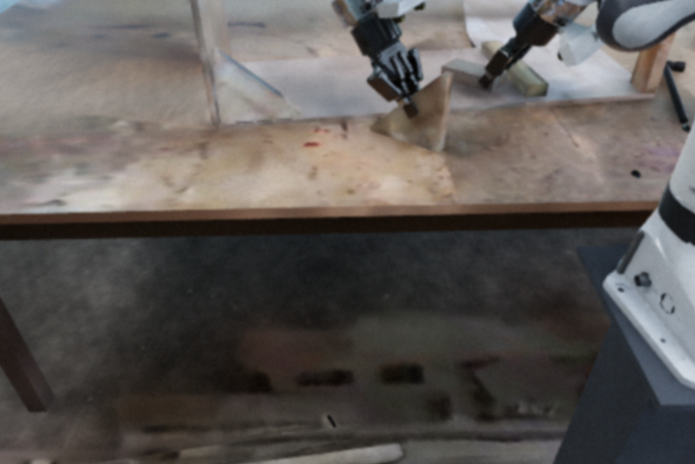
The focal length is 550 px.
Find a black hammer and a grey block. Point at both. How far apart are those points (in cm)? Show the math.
Black hammer: pixel (676, 95), depth ≈ 106.4 cm
Grey block: pixel (472, 71), depth ≈ 108.9 cm
Difference across the image ≈ 38.9 cm
Depth difference = 108.9 - 106.4 = 2.5 cm
Total distance = √(difference across the image² + depth difference²) = √(38.9² + 2.5²) = 39.0 cm
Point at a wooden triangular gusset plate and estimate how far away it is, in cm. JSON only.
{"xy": [430, 125], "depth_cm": 93.3}
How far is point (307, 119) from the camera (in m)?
1.05
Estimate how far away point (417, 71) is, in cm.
95.0
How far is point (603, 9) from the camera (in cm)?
81.7
